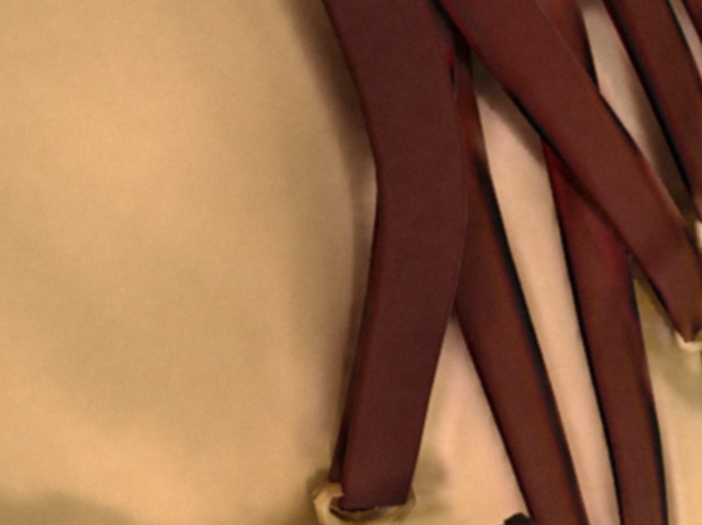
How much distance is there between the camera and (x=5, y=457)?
0.134 metres

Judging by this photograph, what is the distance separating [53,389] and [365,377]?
0.068m

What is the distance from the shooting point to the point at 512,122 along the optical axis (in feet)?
0.436

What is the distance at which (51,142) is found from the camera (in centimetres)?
11.3

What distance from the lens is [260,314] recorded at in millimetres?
135

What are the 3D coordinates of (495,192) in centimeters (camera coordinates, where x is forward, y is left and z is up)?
(13.5, -3.0, 1.4)

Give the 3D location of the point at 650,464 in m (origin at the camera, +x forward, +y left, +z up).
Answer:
(0.175, -0.089, -0.062)

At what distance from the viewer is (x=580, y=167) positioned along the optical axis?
130 mm

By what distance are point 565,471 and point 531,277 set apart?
6.0 centimetres

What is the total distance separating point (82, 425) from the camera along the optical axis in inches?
5.33

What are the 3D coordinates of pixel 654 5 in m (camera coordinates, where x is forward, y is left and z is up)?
(0.119, -0.065, 0.052)

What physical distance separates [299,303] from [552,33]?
0.247 ft

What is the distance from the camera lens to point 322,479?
15.4 cm

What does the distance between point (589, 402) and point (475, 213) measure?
0.227 ft

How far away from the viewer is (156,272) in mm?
127

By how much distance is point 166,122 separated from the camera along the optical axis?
0.384 feet

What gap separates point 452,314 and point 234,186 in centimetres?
5.7
